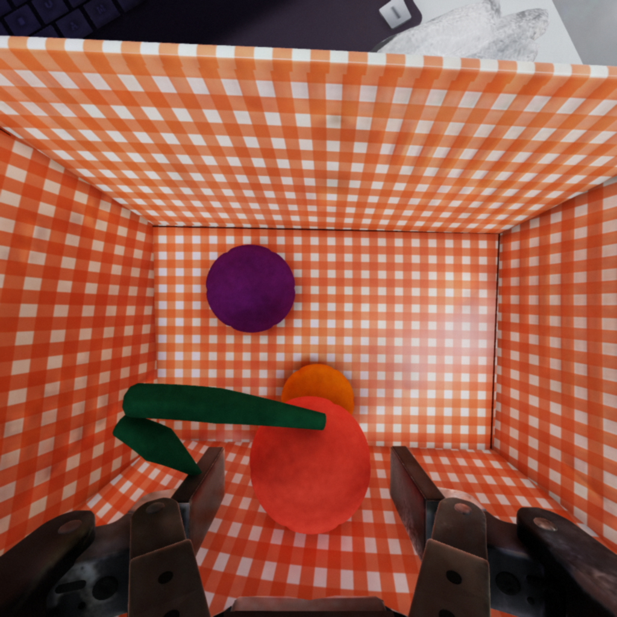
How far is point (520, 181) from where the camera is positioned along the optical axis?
0.12 metres

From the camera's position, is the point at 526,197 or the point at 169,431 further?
the point at 526,197

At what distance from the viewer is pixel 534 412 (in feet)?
0.49

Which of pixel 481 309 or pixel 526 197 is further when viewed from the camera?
pixel 481 309

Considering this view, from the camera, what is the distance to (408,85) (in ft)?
0.28

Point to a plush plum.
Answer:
(250,289)

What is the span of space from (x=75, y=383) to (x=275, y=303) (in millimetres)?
98

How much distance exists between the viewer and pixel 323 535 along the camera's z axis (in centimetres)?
11.5

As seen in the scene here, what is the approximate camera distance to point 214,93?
0.09 meters

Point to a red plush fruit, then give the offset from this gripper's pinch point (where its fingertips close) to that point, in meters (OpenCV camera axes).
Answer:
(328, 445), offset (0.007, -0.020, -0.025)

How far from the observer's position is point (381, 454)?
16.5 cm

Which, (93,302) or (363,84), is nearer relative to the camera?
(363,84)

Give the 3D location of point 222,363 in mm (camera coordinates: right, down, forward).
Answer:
(-53, 34, 173)

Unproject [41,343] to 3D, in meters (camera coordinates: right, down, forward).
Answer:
(-0.111, 0.015, 0.118)

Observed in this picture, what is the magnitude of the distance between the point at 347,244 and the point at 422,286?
0.174ft

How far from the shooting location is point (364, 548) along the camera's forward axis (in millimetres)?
111

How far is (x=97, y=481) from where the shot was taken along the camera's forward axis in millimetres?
135

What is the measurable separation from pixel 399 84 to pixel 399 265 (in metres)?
0.10

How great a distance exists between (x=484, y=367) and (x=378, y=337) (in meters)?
0.07
